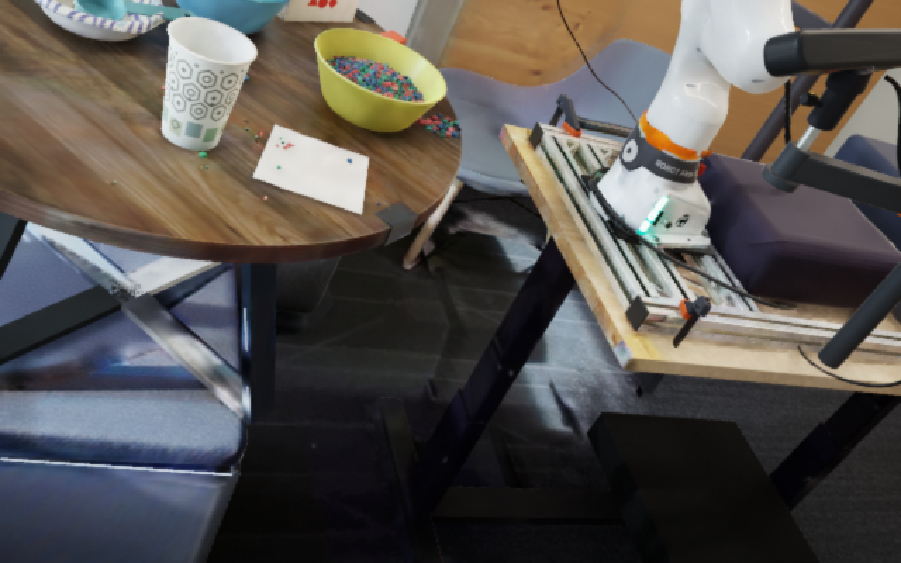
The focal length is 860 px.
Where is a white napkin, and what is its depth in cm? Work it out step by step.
Location: (338, 179)
Edges: (263, 150), (364, 186)
Size in pixels = √((364 - 263)² + (186 - 150)²) = 107 px
Real size ≈ 11.9 cm
Distance from the camera = focal length · real size / size in pixels = 860 · 11.9 / 107 = 95.6 cm
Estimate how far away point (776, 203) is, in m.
1.460
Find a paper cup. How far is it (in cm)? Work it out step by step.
Location: (200, 62)
Edges: (205, 150), (213, 21)
Size in pixels = √((213 - 205)² + (150 - 21)²) = 129 px
Real size ≈ 13.4 cm
Distance from the camera = focal length · real size / size in pixels = 860 · 13.4 / 129 = 89.3 cm
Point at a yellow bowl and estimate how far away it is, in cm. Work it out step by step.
Location: (389, 114)
Edges: (317, 53), (428, 109)
Size in pixels = √((428 - 317)² + (109 - 53)²) = 124 px
Real size ≈ 15.1 cm
Distance from the camera = focal length · real size / size in pixels = 860 · 15.1 / 124 = 104.7 cm
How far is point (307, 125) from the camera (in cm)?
103.8
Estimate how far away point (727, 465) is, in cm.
221.0
